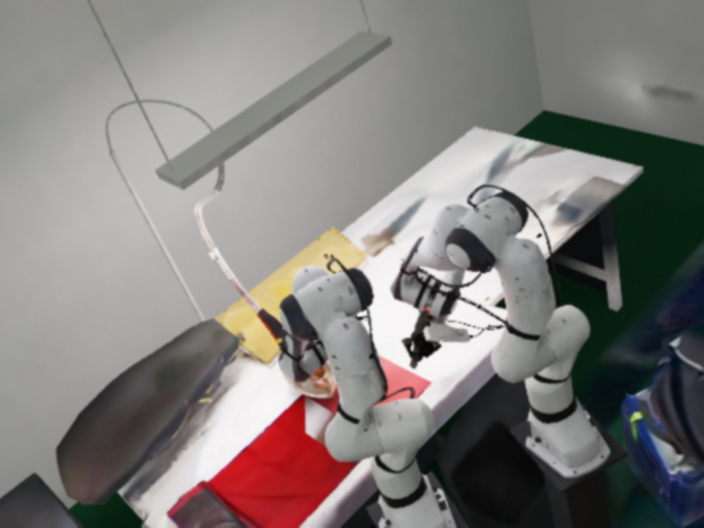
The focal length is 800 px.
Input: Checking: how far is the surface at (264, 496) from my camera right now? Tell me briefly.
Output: The depth is 2.23 metres.
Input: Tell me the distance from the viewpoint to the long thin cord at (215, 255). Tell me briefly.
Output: 2.42 metres or so.
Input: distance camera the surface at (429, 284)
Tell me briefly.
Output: The surface at (429, 284) sits about 2.13 metres away.
